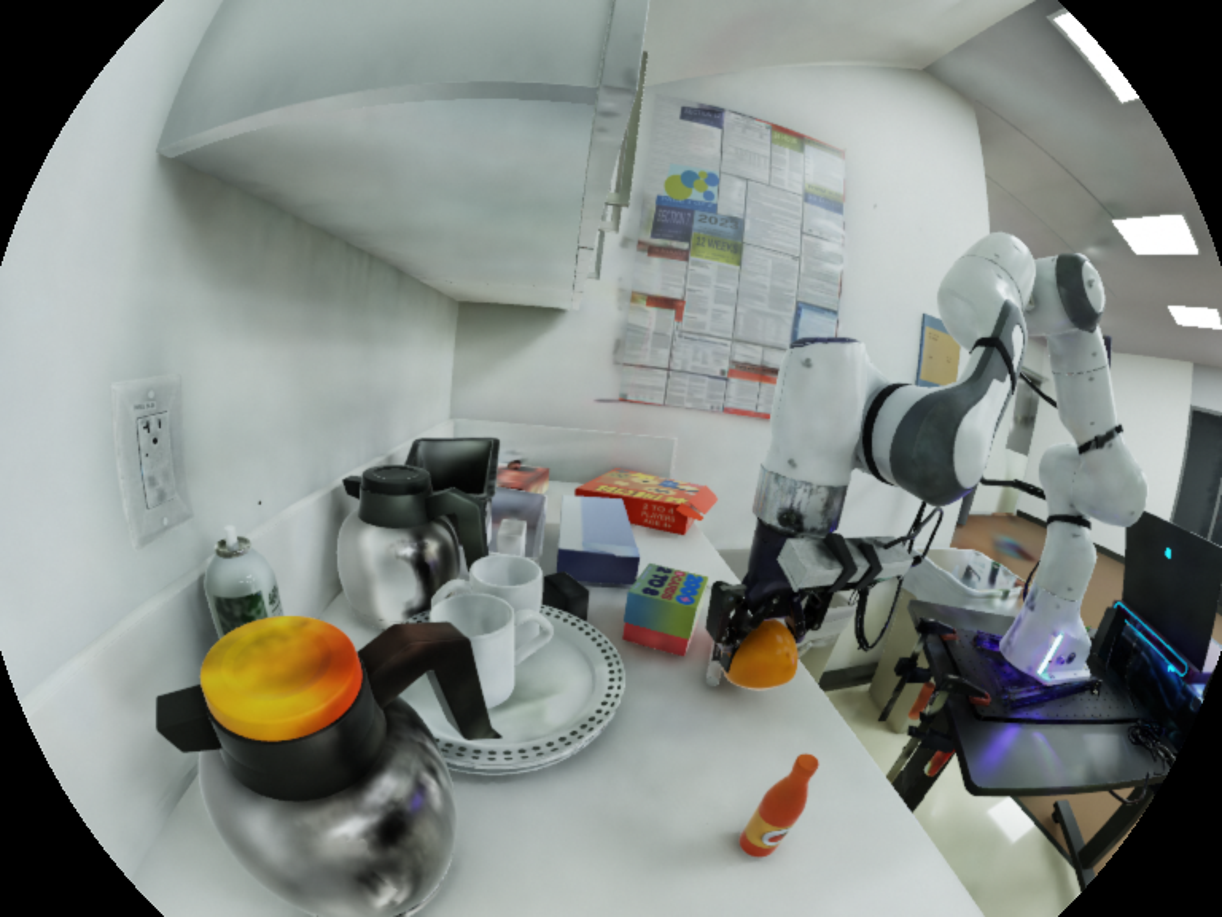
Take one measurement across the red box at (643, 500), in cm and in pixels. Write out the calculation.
Physical size ~ 29.2 cm
Opposite edges: (579, 487), (706, 513)
Size in the image = sqrt((706 - 579)**2 + (513 - 487)**2) = 130 px
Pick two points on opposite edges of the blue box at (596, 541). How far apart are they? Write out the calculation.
Physical size ~ 12.4 cm
Opposite edges: (558, 539), (636, 544)
Size in the image = sqrt((636 - 558)**2 + (544 - 539)**2) = 78 px
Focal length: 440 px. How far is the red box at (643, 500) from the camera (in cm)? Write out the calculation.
Distance from the camera = focal length * physical size / size in the image = 440 * 29.2 / 130 = 98.8 cm
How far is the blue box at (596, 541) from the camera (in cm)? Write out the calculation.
Distance from the camera = focal length * physical size / size in the image = 440 * 12.4 / 78 = 69.9 cm
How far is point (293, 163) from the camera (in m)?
0.22
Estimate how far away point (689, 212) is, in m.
1.11
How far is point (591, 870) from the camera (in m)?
0.22
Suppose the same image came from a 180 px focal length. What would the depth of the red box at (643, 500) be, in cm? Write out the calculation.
Distance from the camera = focal length * physical size / size in the image = 180 * 29.2 / 130 = 40.4 cm
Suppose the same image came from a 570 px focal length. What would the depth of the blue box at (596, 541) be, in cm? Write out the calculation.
Distance from the camera = focal length * physical size / size in the image = 570 * 12.4 / 78 = 90.6 cm
